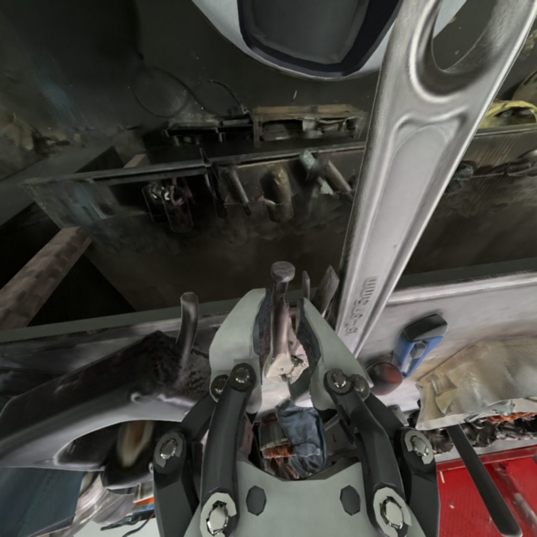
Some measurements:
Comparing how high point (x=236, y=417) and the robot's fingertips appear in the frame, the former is lower.
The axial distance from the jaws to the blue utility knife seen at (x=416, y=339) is 8 mm.
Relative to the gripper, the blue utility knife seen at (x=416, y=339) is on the right.
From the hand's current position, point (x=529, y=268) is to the right.
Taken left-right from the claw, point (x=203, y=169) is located 133 mm left.
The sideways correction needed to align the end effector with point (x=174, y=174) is 188 mm left.
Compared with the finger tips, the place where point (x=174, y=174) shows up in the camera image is higher.
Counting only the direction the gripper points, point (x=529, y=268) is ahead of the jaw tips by 68 mm.
